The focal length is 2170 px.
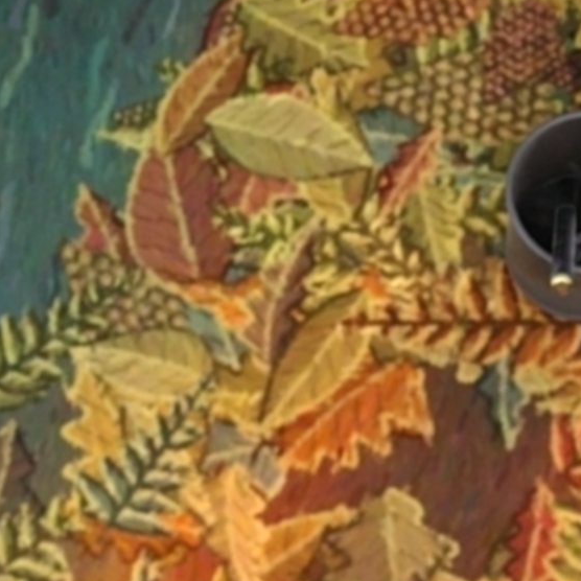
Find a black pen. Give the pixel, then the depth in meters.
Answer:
(567, 202), 1.069 meters

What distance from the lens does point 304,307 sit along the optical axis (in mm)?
1102

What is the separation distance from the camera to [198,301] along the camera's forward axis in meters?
1.106

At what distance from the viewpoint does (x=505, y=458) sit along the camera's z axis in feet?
3.515

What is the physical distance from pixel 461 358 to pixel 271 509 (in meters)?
0.122

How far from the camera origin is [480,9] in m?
1.153

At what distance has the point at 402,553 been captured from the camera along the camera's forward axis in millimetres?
1058

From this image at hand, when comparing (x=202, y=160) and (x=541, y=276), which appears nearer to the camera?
(x=541, y=276)

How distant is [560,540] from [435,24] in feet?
0.934

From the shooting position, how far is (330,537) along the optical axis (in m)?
1.063

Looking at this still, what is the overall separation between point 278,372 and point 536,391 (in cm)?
12.9

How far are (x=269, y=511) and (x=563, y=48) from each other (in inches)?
11.51

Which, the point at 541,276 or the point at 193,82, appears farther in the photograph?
the point at 193,82

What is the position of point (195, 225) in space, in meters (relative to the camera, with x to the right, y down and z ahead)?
(-0.049, -0.034, 1.120)

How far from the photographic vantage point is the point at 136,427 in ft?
3.562

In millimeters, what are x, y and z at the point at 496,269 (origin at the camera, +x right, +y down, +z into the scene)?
(105, -11, 1104)

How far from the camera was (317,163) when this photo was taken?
1.128m
